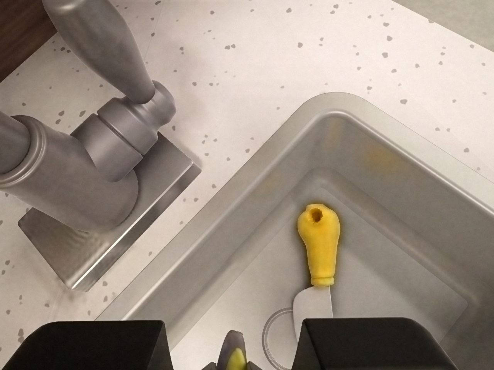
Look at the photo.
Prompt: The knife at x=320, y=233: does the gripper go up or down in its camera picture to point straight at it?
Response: Up.

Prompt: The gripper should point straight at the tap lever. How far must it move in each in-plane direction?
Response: Left: 0.036 m, then up: 0.134 m.

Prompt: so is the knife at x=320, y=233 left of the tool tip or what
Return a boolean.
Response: False

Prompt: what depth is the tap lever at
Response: Around 0.114 m.

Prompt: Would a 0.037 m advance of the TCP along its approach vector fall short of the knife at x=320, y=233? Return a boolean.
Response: True

